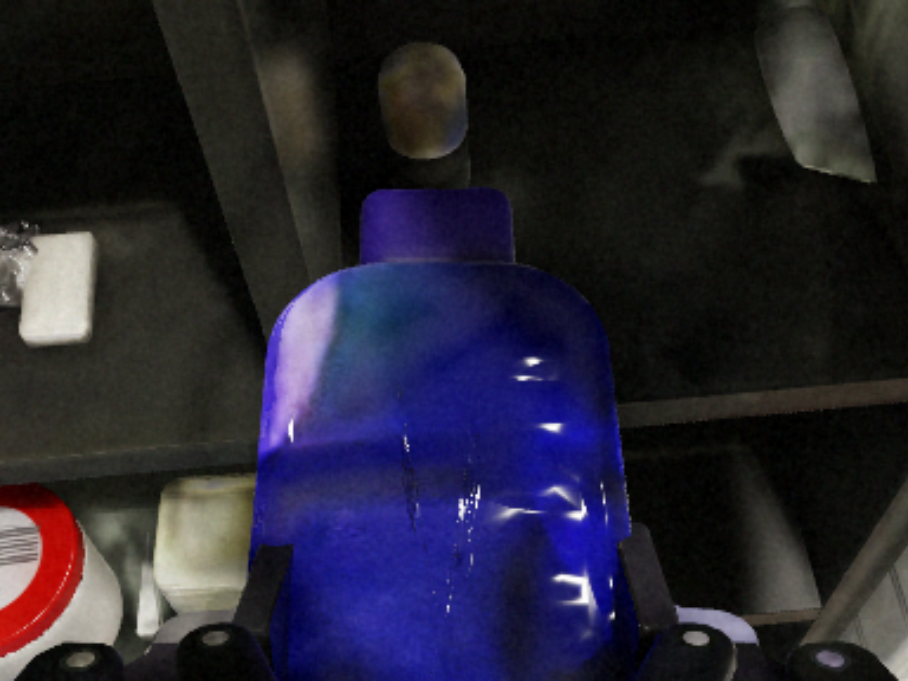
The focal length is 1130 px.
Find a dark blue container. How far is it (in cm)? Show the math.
Location: (431, 400)
Opposite edges: (257, 471), (624, 471)
Apparent span = 624 − 257 = 367 px
Real span ≈ 6.9 cm
Distance = focal length × real span ÷ apparent span = 1130 × 6.9 ÷ 367 = 21.2 cm
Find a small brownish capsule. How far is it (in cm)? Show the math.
Location: (422, 98)
Opposite edges: (383, 118), (465, 114)
Apparent span = √((465 − 383)² + (118 − 114)²) = 82 px
Real span ≈ 3.2 cm
Distance = focal length × real span ÷ apparent span = 1130 × 3.2 ÷ 82 = 44.1 cm
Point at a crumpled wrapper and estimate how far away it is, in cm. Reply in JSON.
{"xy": [8, 254], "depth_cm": 44.9}
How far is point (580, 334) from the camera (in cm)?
22.7
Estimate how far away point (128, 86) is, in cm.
52.6
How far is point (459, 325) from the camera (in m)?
0.23
